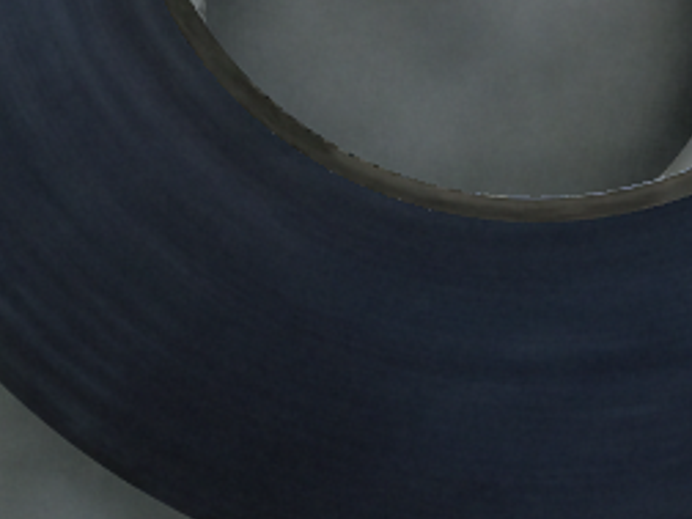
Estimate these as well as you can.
camera to the spot at (x=550, y=432) distance pls
Round it. Reply in plain English.
4 inches.
What is the distance between the spot at (x=259, y=168) and the spot at (x=39, y=311), measured point to point? Round it. Reply in plain English.
roughly 1 inch
What's the distance from my viewpoint to the spot at (x=39, y=311)? Round it. Reply in plain English.
That's 4 inches.
What's the straight distance from the spot at (x=108, y=138) over to the spot at (x=550, y=432)? Round it. Reply in plain English.
Estimated: 2 inches.
